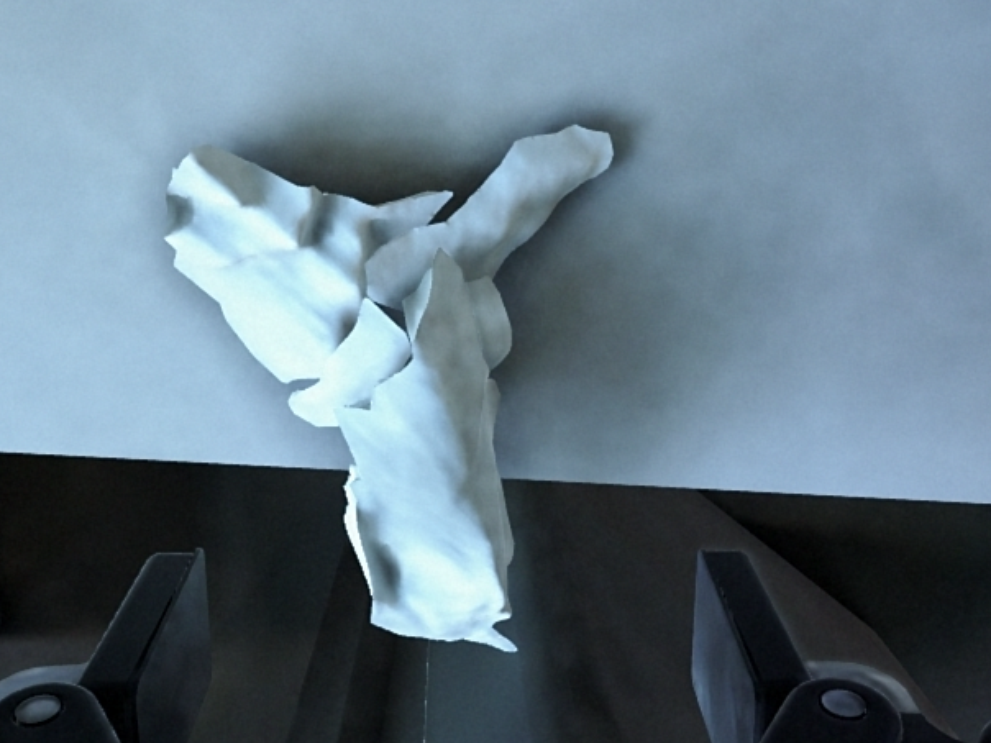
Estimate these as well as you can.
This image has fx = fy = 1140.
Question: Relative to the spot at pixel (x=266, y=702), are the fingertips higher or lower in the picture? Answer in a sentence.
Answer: In the picture, the fingertips appear higher than the spot at pixel (x=266, y=702).

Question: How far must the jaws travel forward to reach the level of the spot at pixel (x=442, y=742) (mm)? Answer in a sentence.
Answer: The approach depth from the fingertips to the spot at pixel (x=442, y=742) is about 218mm.

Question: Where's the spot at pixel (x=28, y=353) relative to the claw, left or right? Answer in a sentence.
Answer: To bring the tool in line with the spot at pixel (x=28, y=353), nudge it left.

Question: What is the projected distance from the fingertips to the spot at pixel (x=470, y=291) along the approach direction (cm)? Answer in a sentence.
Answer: The approach depth from the fingertips to the spot at pixel (x=470, y=291) is about 3.1cm.

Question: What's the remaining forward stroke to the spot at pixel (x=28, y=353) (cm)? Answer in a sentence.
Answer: Along the tool axis, the spot at pixel (x=28, y=353) sits beyond the tool tip by 4.4cm.

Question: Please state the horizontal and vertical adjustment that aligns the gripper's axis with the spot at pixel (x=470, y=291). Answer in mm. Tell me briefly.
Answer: It's 3mm right and 39mm up in the gripper's frame.

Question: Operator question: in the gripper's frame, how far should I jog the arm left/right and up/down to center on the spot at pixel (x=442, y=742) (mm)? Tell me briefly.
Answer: It's 9mm left and 181mm down.

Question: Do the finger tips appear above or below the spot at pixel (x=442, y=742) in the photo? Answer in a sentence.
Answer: In the photo, the finger tips are above the spot at pixel (x=442, y=742).

